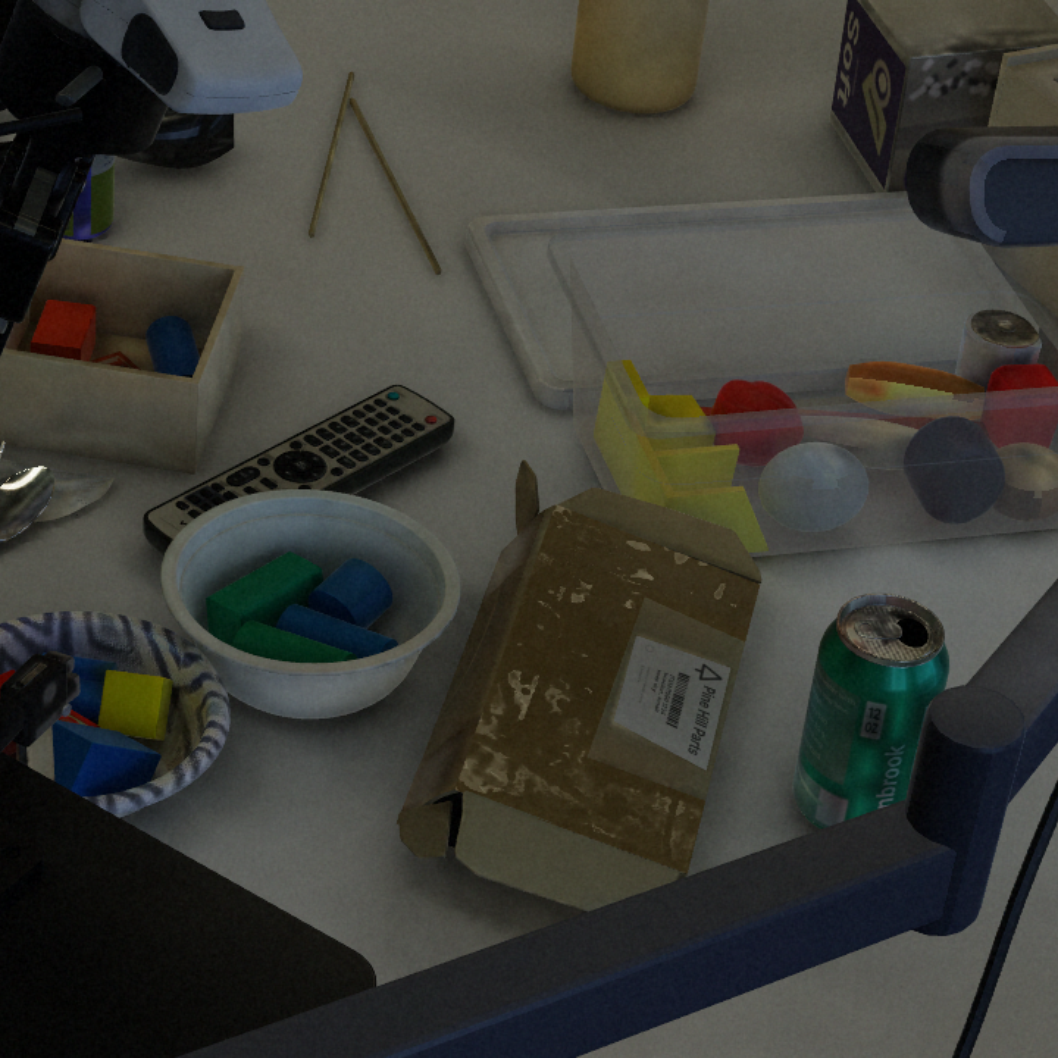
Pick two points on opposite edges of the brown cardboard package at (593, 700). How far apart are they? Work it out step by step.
Real size ≈ 14.5 cm
Endpoints: (461, 656), (719, 742)
Size in pixels = sqrt((719 - 461)^2 + (742 - 656)^2) = 272 px
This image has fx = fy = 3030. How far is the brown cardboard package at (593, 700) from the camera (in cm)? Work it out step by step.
Depth = focal length * real size / size in pixels = 3030 * 14.5 / 272 = 161.5 cm
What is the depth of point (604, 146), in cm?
210.0
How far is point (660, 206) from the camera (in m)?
2.015
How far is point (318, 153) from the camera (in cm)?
204.4
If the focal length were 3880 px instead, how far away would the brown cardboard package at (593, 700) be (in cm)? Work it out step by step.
Depth = focal length * real size / size in pixels = 3880 * 14.5 / 272 = 206.8 cm
